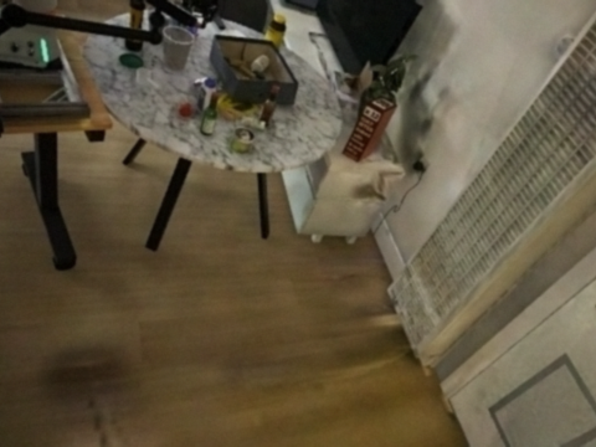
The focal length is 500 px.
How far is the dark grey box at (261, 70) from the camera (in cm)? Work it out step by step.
Real size ≈ 32.5 cm
Opposite edges: (213, 67), (291, 72)
Size in the image = sqrt((291 - 213)^2 + (72 - 67)^2) = 78 px
Depth = focal length * real size / size in the image = 500 * 32.5 / 78 = 208.3 cm
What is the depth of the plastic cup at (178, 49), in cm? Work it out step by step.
Real size ≈ 17.2 cm
Opposite edges: (178, 26), (178, 70)
Size in the image = 70 - 26 = 44 px
Depth = focal length * real size / size in the image = 500 * 17.2 / 44 = 195.5 cm
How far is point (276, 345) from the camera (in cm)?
223.1
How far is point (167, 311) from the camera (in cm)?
212.4
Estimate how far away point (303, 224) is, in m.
2.540
